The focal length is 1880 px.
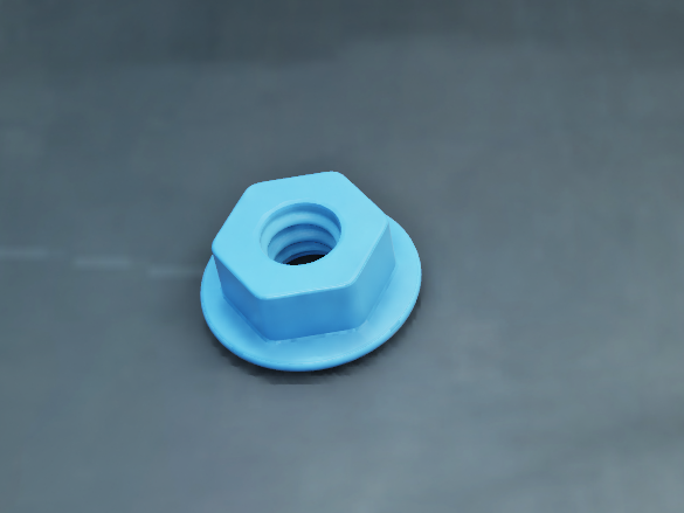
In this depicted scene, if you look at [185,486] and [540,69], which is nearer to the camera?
[185,486]

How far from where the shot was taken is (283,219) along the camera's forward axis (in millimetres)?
290

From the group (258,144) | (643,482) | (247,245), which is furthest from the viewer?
(258,144)

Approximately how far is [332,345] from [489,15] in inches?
3.14

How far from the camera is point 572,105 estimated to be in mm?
315

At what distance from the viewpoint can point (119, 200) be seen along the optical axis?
12.36 inches

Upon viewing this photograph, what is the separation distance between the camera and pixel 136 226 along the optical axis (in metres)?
0.310

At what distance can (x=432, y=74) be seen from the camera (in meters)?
0.324

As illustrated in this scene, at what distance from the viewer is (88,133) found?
1.069 ft

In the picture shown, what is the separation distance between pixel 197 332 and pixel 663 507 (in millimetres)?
78

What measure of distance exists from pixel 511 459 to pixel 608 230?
0.046 meters

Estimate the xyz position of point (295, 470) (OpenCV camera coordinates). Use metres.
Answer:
(-0.007, 0.031, 0.273)

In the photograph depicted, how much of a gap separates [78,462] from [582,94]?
10.5cm

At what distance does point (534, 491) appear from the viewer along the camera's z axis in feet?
0.868

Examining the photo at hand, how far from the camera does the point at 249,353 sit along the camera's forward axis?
0.932ft

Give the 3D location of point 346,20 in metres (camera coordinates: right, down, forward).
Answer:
(0.001, -0.042, 0.336)

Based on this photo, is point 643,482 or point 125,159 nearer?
point 643,482
